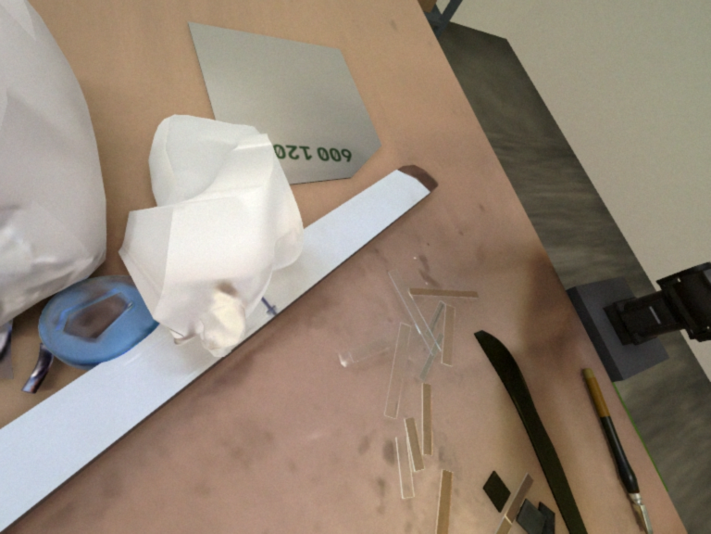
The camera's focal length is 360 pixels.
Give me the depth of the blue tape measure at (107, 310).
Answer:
Estimated at 25.2 centimeters.
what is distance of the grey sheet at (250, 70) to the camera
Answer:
About 44.9 centimeters.
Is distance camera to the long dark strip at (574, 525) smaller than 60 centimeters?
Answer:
Yep
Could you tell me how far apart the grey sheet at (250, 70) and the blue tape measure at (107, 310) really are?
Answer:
roughly 33.8 centimeters
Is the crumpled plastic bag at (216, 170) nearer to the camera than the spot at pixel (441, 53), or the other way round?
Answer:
the crumpled plastic bag at (216, 170)
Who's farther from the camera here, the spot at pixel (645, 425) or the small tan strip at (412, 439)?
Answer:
The farther one is the spot at pixel (645, 425).
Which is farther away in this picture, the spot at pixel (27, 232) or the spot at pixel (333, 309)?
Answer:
The spot at pixel (333, 309) is further.
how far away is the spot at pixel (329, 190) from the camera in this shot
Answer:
Around 42.2 centimeters.
